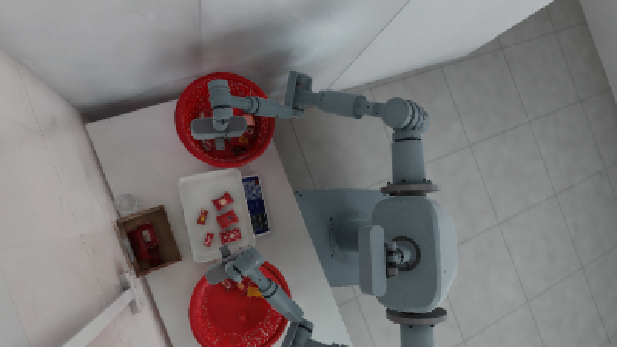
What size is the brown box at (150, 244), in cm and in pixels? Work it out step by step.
True size: about 21.5 cm
Opposite edges: (138, 211), (159, 269)
Size in pixels = sqrt((159 - 138)^2 + (269 - 211)^2) = 62 px
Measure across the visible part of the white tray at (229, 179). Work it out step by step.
True size: about 21.7 cm
Opposite edges: (185, 221), (248, 207)
Size in pixels = sqrt((248 - 185)^2 + (221 - 207)^2) = 65 px
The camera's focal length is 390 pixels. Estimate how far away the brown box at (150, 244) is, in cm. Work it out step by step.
Depth = focal length * true size / size in pixels = 390 * 21.5 / 62 = 135.2 cm
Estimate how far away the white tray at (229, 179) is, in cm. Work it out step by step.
Depth = focal length * true size / size in pixels = 390 * 21.7 / 65 = 130.2 cm
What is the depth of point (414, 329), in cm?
103.3
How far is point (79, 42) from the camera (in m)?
0.947
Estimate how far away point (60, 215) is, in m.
0.863
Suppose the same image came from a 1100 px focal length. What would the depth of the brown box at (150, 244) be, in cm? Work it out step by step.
Depth = focal length * true size / size in pixels = 1100 * 21.5 / 62 = 381.5 cm
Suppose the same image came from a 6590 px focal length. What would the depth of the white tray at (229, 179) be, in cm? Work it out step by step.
Depth = focal length * true size / size in pixels = 6590 * 21.7 / 65 = 2200.0 cm
